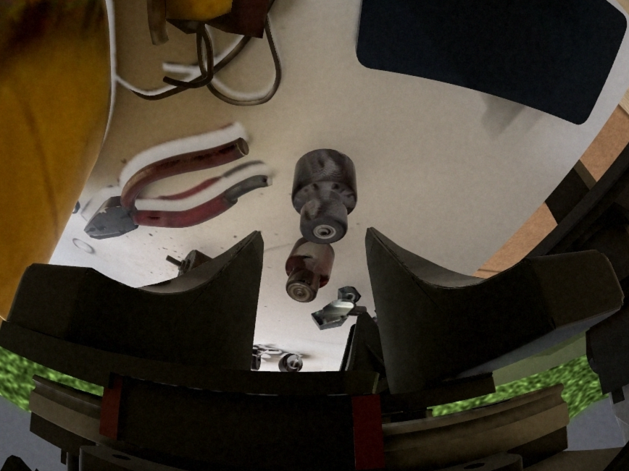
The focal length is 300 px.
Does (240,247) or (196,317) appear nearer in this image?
(196,317)

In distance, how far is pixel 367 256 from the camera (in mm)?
143

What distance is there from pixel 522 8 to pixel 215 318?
180 millimetres

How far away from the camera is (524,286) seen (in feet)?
0.11

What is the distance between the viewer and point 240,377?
0.087 feet

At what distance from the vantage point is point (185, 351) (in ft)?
0.21

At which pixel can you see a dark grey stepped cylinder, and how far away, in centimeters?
(327, 173), 15.2 centimeters

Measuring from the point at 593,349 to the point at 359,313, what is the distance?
24.0 centimetres

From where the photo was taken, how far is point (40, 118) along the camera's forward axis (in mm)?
73

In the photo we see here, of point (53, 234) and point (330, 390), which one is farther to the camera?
point (53, 234)

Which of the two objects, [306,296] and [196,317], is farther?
[306,296]

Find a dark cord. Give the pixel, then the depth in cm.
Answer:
[202,80], 12.9 cm

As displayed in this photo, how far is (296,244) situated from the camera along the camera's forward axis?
0.23m

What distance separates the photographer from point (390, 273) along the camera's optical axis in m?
0.10

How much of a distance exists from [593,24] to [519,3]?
0.171 ft

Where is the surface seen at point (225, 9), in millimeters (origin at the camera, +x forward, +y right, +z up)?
(85, -34, 83)

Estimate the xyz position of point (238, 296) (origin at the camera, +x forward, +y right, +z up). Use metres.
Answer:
(0.107, -0.028, -0.023)

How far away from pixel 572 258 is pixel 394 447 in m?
0.04

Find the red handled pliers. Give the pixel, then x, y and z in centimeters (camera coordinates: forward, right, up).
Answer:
(103, 221), at (21.0, -17.9, 0.9)

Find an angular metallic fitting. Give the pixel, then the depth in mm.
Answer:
(344, 305), 285 mm

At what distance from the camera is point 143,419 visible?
25 mm

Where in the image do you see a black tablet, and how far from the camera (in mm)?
[461, 40], 105 mm
